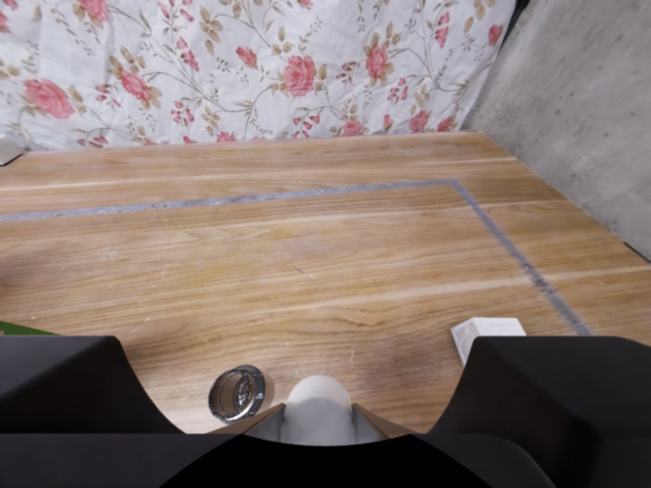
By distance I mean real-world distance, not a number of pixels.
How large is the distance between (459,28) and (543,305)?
61.7 centimetres

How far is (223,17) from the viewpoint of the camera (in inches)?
16.38

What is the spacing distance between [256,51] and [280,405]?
659 millimetres

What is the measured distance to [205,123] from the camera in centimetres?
55.6

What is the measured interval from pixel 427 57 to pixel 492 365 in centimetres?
72.8

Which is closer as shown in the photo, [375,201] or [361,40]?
[375,201]

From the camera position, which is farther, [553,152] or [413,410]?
[553,152]

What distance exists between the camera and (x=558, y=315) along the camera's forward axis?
0.287m

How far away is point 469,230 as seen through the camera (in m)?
0.385

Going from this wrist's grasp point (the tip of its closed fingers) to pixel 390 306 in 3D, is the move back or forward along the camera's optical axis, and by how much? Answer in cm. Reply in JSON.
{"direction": "forward", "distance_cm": 18.5}

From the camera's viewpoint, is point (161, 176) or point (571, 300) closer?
point (571, 300)

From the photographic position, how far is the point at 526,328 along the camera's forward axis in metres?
0.276

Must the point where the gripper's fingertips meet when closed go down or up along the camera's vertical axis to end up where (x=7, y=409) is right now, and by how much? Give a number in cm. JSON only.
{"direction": "up", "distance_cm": 7.7}

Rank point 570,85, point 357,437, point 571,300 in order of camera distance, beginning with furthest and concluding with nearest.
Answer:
point 570,85 > point 571,300 > point 357,437

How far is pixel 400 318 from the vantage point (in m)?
0.282

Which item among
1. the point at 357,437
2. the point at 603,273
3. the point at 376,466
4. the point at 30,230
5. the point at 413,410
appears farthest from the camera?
the point at 30,230

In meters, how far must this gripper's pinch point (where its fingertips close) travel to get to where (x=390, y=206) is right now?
0.387

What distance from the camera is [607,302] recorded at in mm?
300

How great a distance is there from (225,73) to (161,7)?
0.445 ft

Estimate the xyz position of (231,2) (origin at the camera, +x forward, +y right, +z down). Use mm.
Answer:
(403, -190, -489)

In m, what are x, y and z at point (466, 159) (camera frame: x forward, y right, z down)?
(0.540, 0.383, -0.229)

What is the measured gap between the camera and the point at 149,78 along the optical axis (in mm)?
475

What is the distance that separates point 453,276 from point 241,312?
1.099 ft

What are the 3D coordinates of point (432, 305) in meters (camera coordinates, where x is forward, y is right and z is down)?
(0.294, 0.159, 0.091)

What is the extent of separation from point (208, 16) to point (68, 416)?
26.07 inches

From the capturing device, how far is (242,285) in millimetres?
309

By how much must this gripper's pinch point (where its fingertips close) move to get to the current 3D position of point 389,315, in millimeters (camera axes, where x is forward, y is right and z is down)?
(177, 96, 12)
